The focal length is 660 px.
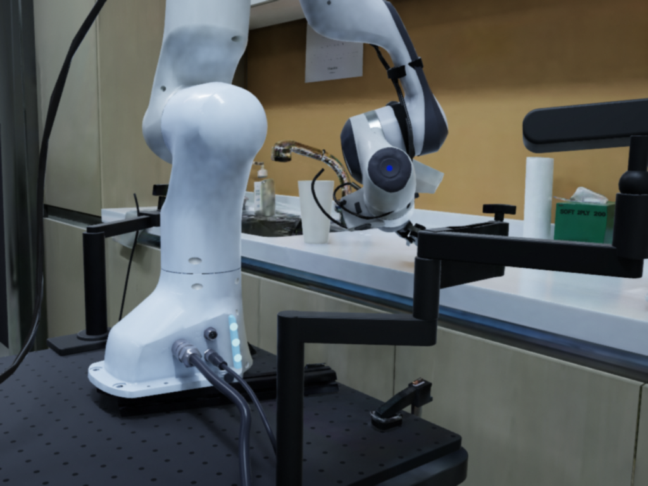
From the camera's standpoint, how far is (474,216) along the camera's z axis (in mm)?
1850

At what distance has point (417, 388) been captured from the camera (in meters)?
0.846

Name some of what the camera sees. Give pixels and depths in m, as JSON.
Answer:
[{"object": "faucet", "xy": [283, 150], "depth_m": 1.940}, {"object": "white paper towel roll", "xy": [538, 178], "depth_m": 1.575}, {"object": "soap bottle", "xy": [261, 194], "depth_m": 2.360}]

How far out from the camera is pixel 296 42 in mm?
2434

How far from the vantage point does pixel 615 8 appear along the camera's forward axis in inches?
60.28

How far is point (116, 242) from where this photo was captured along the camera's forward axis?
224.1 cm

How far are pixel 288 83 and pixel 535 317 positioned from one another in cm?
167.9

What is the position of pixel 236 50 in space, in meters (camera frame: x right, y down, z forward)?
(-0.116, -0.257, 0.886)

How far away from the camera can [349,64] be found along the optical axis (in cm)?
222.5

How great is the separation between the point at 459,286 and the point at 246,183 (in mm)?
454

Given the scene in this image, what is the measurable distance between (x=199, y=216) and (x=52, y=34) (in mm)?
2138

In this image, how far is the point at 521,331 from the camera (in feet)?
3.623

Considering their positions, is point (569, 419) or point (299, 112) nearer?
point (569, 419)

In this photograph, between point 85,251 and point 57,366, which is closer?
point 57,366

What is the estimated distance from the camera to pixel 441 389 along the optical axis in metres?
1.219

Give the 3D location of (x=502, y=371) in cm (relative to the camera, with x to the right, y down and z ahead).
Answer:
(29.9, 21.4, 111.2)

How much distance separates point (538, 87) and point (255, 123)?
3.659 ft

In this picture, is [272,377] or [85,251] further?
[85,251]
